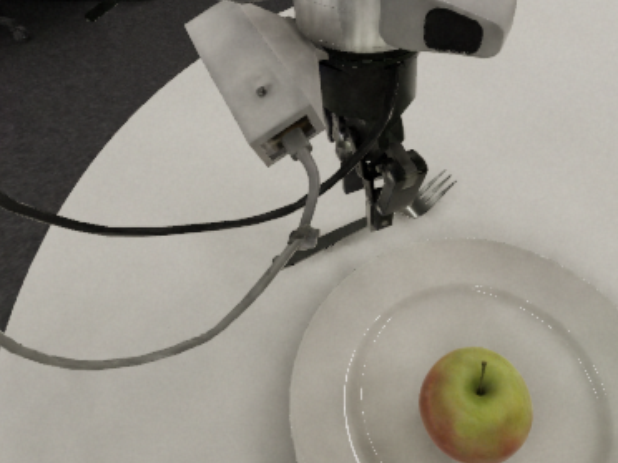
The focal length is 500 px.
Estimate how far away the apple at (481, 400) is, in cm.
29.5
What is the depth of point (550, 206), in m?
0.482
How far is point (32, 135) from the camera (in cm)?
176.2
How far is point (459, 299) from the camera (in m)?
0.404
